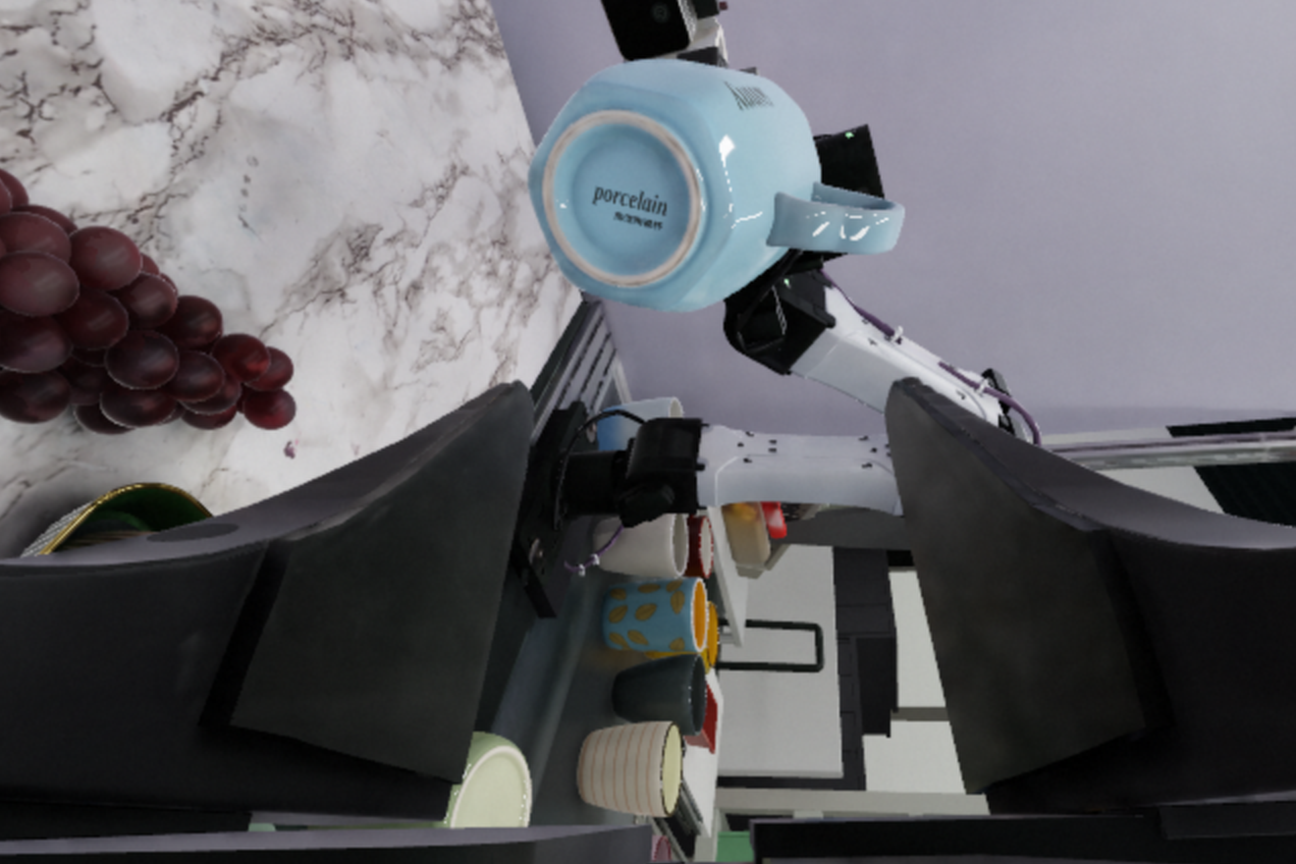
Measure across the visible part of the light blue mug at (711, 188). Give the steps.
Physical span ≈ 7.0 cm
Opposite edges: (672, 59), (742, 287)
Span in the image = √((742 − 672)² + (287 − 59)²) = 239 px
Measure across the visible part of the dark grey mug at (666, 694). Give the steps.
Physical span ≈ 12.6 cm
Opposite edges: (611, 694), (707, 694)
Span in the image = 707 − 611 = 96 px
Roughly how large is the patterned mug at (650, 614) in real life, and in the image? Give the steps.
Physical span ≈ 13.8 cm
Opposite edges: (599, 614), (707, 614)
Span in the image = 707 − 599 = 108 px
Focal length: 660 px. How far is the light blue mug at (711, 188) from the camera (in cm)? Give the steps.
Distance from the camera = focal length × physical span / span in the image = 660 × 7.0 / 239 = 19.3 cm
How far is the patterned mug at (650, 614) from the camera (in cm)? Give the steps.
Distance from the camera = focal length × physical span / span in the image = 660 × 13.8 / 108 = 84.3 cm
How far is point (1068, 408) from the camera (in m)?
0.941
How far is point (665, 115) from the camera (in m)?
0.172
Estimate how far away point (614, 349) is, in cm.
93.1
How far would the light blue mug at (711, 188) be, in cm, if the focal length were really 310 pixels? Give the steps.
Distance from the camera = focal length × physical span / span in the image = 310 × 7.0 / 239 = 9.1 cm
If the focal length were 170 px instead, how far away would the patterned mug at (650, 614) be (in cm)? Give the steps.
Distance from the camera = focal length × physical span / span in the image = 170 × 13.8 / 108 = 21.7 cm
